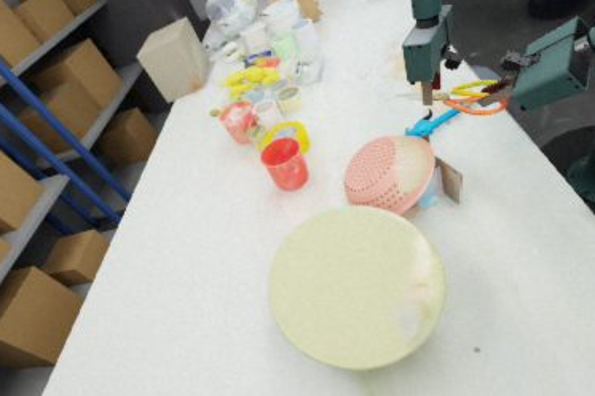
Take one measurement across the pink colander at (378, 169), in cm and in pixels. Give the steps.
True size: about 19.0 cm
Edge pixels: (347, 163), (430, 180)
Apparent size = sqrt((430 - 347)^2 + (180 - 163)^2) = 85 px
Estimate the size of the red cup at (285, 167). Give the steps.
True size: about 15.1 cm
Edge pixels: (276, 140), (293, 189)
Apparent size = sqrt((293 - 276)^2 + (189 - 140)^2) = 52 px
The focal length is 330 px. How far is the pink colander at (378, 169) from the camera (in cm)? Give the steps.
Distance from the camera = focal length * true size / apparent size = 330 * 19.0 / 85 = 73.8 cm
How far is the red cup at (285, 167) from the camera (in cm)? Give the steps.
Distance from the camera = focal length * true size / apparent size = 330 * 15.1 / 52 = 95.8 cm
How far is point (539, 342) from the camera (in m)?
0.51
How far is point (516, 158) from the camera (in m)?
0.74
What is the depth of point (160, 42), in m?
1.62
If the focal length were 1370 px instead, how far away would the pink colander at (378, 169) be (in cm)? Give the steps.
Distance from the camera = focal length * true size / apparent size = 1370 * 19.0 / 85 = 306.2 cm
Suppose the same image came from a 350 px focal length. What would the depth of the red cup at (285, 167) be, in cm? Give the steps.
Distance from the camera = focal length * true size / apparent size = 350 * 15.1 / 52 = 101.6 cm
